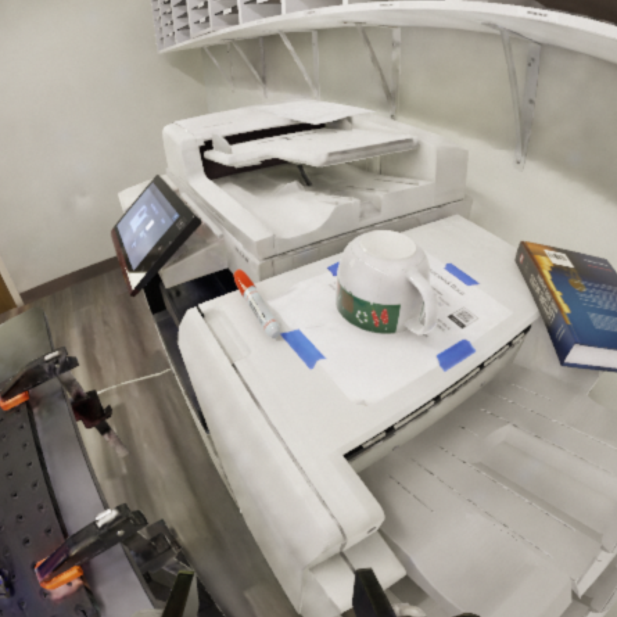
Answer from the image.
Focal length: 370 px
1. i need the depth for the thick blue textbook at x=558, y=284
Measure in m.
0.455 m
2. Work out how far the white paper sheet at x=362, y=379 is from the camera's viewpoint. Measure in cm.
38.7 cm
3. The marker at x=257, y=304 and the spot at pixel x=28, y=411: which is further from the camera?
the marker at x=257, y=304
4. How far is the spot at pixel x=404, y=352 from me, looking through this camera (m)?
0.416 m
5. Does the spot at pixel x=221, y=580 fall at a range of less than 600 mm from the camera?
no
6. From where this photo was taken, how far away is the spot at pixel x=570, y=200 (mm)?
623 mm
